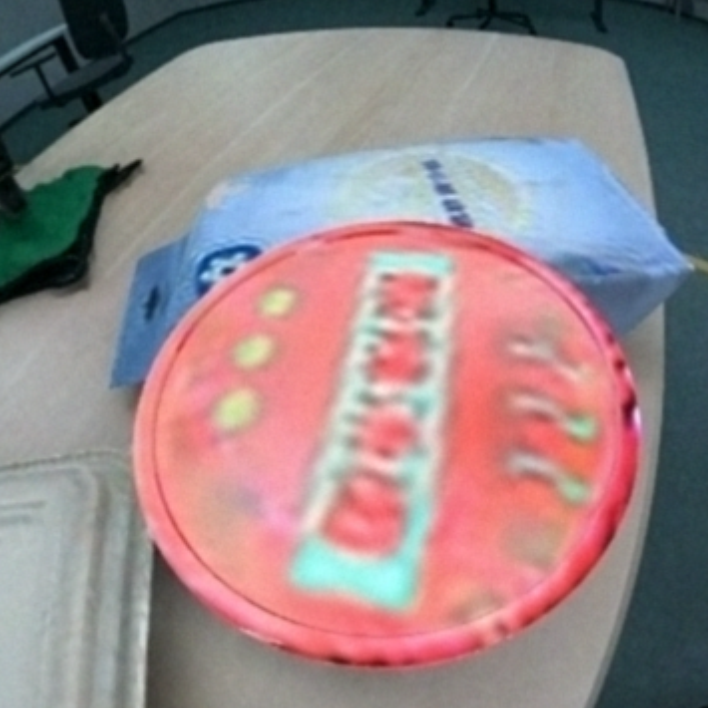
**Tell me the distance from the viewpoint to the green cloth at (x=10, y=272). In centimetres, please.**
30.6 cm

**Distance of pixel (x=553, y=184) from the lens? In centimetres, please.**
20.5 cm

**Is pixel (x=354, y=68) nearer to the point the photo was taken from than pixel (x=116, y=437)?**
no

